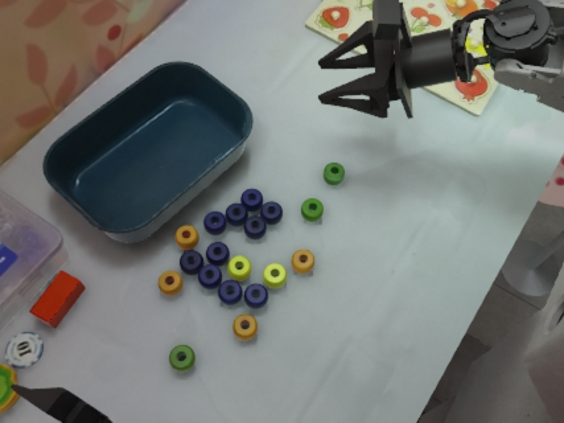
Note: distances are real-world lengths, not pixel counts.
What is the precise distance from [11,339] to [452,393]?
82.7cm

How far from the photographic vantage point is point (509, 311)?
4.794 feet

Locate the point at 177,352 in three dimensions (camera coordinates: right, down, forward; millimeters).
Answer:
(-113, 153, 628)

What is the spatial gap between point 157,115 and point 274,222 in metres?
0.228

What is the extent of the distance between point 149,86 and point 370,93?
0.998 ft

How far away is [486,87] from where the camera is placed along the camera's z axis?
83.5 cm

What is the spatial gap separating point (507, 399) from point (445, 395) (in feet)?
1.901

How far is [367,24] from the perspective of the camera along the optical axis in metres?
0.641

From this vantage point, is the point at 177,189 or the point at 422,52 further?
the point at 177,189

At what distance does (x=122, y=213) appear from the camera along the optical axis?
71.9 cm

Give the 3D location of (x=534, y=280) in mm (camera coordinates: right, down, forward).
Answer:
(659, 181, 1489)

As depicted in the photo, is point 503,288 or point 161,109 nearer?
point 161,109

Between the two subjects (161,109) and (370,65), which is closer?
(370,65)

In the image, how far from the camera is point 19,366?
2.067 feet

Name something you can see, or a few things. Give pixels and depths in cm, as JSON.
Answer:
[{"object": "yellow bead", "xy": [271, 271], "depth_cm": 67.9}, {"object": "orange bead", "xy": [178, 286], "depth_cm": 66.4}, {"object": "dark blue storage tray", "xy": [102, 173], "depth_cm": 74.4}, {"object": "green bead", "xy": [184, 348], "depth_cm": 63.0}]

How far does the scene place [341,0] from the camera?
0.905 metres

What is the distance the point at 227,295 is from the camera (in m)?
0.660

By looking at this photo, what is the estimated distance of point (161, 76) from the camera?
30.06 inches
